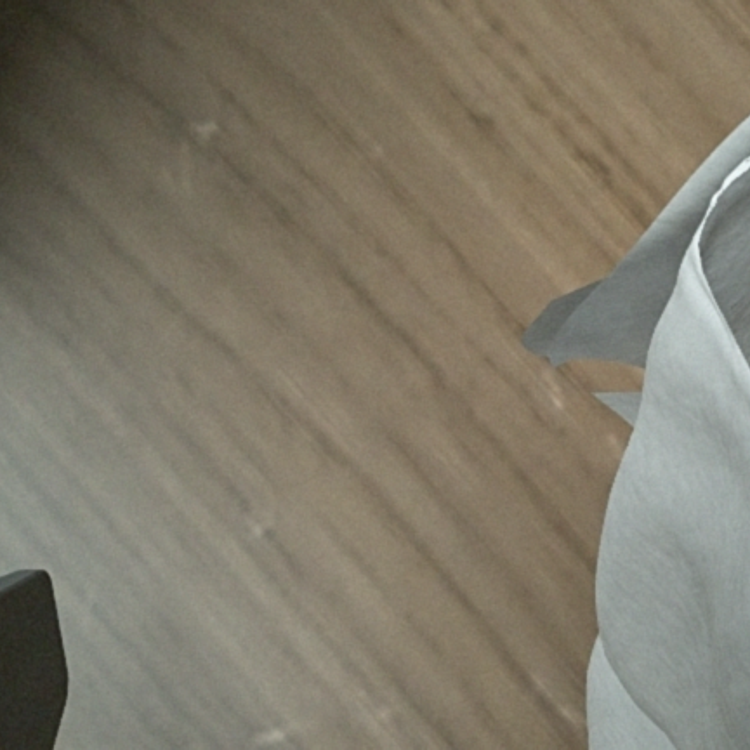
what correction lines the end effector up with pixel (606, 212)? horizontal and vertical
0.7 centimetres to the right, 0.6 centimetres up

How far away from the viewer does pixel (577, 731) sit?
about 21.0 centimetres

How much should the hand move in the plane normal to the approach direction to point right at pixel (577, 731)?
0.1 centimetres to the right, 5.9 centimetres down

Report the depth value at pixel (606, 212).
about 23.0 centimetres

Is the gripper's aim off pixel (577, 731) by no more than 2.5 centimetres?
no

